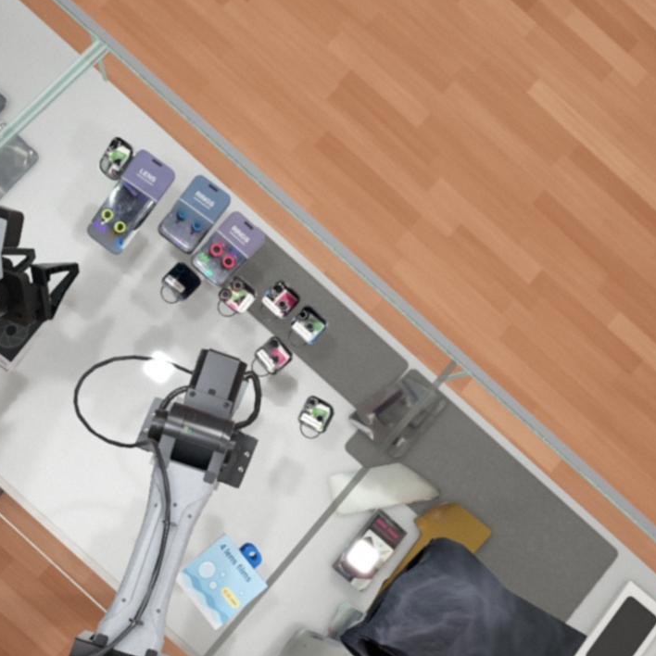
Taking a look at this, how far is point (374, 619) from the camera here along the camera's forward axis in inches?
41.18

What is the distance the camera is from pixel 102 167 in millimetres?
1148

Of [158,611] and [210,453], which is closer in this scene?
[158,611]

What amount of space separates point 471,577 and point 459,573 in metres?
0.022

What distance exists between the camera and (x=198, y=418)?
77.4 cm

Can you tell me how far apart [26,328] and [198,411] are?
1.364ft

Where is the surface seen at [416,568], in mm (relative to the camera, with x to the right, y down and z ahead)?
(123, 335, 1084)

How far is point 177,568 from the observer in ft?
2.396

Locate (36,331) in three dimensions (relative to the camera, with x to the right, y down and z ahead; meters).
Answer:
(-0.405, 0.004, 1.072)

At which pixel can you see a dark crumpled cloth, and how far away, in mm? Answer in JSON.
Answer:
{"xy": [472, 638], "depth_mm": 1107}

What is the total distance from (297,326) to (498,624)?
51.5 centimetres

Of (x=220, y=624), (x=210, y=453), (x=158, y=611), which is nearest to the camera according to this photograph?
(x=158, y=611)

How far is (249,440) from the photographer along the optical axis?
979 mm

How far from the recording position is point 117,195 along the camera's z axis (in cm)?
114.4

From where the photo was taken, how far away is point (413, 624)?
3.470ft

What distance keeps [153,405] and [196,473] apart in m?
0.230

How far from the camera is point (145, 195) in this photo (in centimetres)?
115.0

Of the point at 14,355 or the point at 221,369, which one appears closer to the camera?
the point at 221,369
